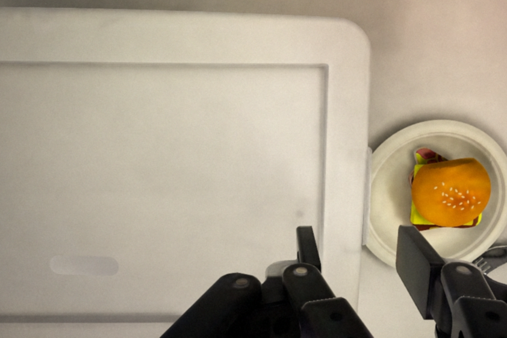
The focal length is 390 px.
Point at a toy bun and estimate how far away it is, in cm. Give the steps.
Location: (457, 191)
Edges: (412, 200), (491, 187)
Size in the image = √((491 - 412)² + (200 - 187)²) = 80 px
Physical size ≈ 6.7 cm
Distance = focal length · physical size / size in the image = 390 · 6.7 / 80 = 32.7 cm
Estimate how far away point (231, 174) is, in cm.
22.0
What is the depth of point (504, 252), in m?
0.387
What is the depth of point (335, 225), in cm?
22.3
